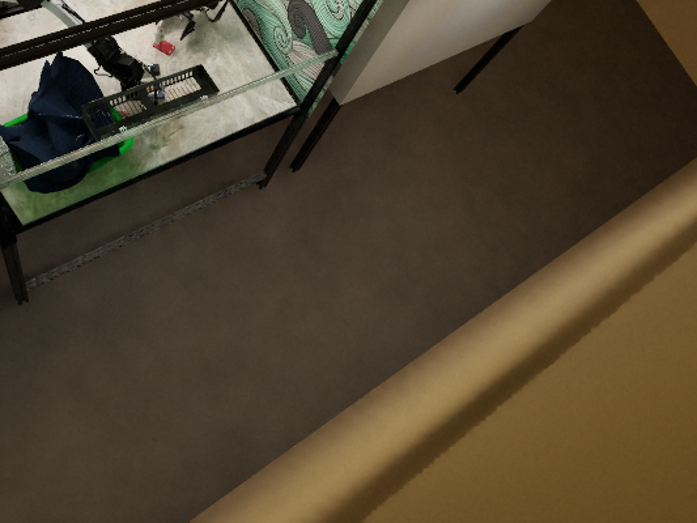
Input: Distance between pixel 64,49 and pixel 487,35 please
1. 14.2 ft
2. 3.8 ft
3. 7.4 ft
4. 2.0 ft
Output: 3. 7.4 ft
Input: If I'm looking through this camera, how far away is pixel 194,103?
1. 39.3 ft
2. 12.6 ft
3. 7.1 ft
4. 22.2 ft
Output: 3. 7.1 ft
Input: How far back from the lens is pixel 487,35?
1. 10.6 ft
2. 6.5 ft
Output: 1. 10.6 ft
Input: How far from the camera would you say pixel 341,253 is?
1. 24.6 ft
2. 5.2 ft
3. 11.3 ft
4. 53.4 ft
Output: 3. 11.3 ft
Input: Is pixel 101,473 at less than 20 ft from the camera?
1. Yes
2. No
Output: 1. Yes
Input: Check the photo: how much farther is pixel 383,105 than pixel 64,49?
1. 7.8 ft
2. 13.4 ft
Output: 1. 7.8 ft
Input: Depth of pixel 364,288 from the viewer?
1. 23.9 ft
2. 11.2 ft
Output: 2. 11.2 ft
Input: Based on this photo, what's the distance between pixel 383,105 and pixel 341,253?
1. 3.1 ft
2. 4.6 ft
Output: 1. 3.1 ft
